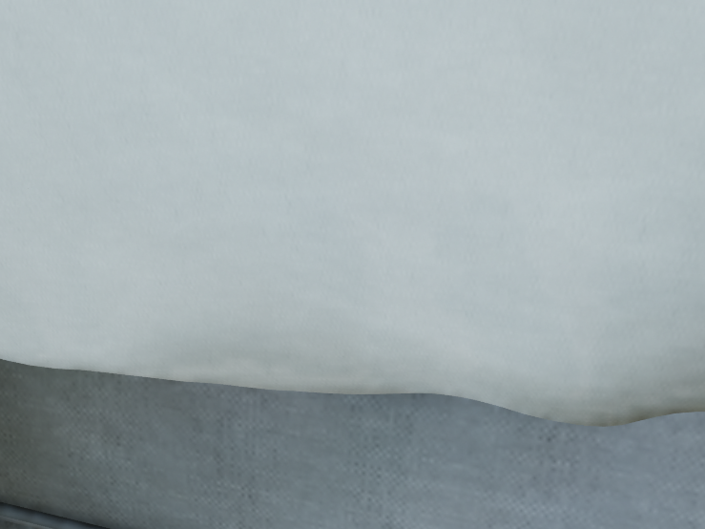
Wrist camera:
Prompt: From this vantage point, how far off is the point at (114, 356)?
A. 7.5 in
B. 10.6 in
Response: A

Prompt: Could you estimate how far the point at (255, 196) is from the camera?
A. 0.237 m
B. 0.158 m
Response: B

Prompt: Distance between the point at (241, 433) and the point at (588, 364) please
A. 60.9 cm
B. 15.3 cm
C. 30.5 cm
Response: B

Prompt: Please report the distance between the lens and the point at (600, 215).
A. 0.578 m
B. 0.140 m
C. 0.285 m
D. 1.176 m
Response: B

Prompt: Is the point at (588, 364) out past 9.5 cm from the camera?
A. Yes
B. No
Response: A

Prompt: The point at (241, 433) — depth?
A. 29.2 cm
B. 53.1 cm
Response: A

